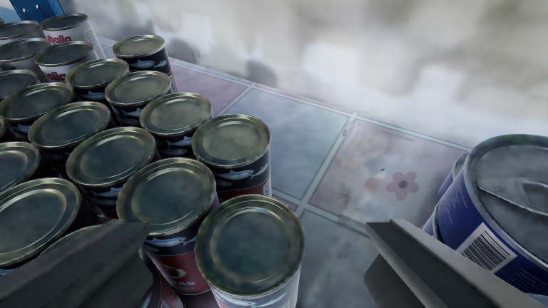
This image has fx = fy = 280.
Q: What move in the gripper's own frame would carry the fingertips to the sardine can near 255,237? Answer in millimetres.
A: 5 millimetres to the left, 18 millimetres down and 48 millimetres forward
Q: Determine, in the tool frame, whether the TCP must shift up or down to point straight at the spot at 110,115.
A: up
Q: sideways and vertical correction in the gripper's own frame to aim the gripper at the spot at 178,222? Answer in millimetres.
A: 46 millimetres to the left and 12 millimetres down
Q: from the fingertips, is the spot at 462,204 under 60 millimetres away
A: nope
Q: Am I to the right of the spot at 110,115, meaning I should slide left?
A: yep
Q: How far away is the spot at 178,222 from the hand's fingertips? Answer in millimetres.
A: ~71 millimetres
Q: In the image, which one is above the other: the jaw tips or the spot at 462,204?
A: the spot at 462,204
